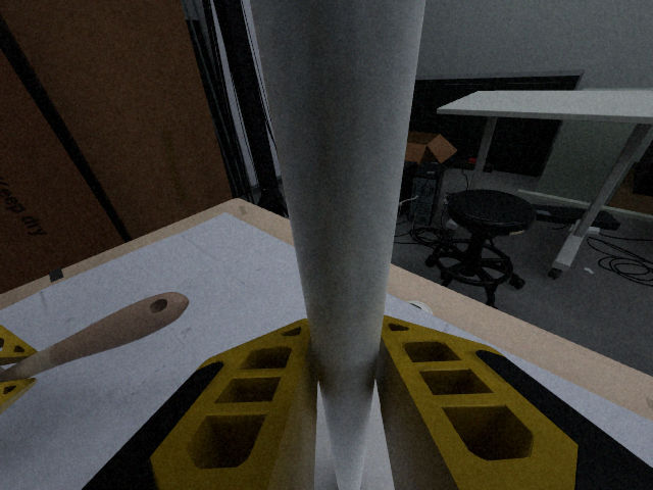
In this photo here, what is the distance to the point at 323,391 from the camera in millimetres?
79

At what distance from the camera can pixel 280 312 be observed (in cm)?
40.1

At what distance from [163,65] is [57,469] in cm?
187.1

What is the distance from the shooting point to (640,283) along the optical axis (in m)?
1.22

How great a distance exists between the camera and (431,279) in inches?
53.57

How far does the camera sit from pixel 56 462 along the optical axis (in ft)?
0.85

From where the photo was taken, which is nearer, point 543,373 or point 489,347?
point 489,347

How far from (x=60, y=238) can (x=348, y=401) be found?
1.68 metres

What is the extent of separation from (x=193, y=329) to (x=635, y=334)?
5.215 feet

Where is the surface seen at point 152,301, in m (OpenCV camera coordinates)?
(-0.110, 0.036, 0.163)

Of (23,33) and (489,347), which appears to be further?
(23,33)

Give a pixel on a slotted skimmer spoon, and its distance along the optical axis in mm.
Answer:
[149,320], 160 mm

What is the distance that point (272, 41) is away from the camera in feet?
0.08

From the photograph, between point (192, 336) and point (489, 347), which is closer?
point (489, 347)

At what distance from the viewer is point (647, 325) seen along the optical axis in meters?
1.05

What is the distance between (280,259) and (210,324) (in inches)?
6.82

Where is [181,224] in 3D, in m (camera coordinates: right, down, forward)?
(-0.397, -0.057, 0.699)

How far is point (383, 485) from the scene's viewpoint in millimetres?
212
